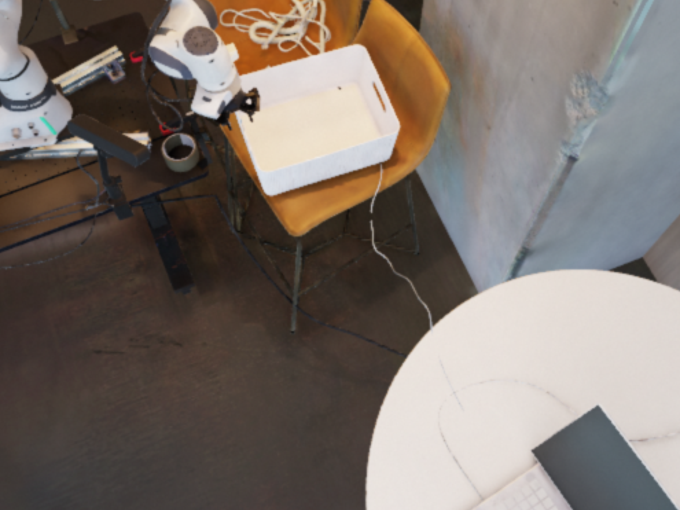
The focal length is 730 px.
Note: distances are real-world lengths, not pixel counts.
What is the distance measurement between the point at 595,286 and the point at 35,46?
1651 mm

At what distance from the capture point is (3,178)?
190.4 cm

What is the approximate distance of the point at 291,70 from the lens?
1.946m

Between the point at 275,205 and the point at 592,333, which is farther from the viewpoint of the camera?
the point at 275,205

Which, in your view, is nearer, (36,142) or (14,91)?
(14,91)

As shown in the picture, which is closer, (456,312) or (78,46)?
(456,312)

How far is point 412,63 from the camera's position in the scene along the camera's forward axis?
186.4 cm

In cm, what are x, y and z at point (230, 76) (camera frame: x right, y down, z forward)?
(-23.8, -38.8, 158.9)

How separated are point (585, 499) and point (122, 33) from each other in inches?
67.52

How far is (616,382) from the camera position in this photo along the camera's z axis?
1407mm

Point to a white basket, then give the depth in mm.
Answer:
[329, 132], 2024 mm

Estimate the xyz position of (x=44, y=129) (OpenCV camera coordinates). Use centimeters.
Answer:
(-74.1, -31.5, 186.8)

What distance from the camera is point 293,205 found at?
75.89 inches

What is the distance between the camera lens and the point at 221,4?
2.231 meters

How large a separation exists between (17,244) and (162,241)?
726mm

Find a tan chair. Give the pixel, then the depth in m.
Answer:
[418,101], 1.904 m

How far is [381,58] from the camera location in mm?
1988

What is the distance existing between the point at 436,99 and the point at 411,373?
2.455 feet

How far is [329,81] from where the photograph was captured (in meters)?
2.047
